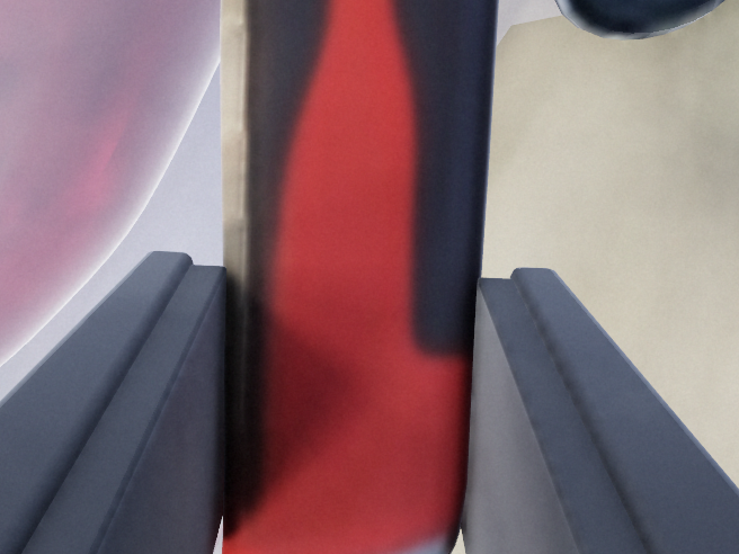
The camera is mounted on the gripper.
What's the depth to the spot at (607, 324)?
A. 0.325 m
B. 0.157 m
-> B.
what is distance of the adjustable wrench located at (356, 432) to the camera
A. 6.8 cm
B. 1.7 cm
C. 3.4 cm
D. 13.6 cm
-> A.
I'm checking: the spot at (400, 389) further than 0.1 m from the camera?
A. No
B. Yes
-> A.
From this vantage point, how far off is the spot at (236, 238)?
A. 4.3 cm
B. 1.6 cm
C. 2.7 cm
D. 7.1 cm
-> D.
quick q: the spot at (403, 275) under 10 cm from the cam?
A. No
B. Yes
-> B.
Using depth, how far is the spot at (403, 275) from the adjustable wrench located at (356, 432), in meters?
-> 0.014 m
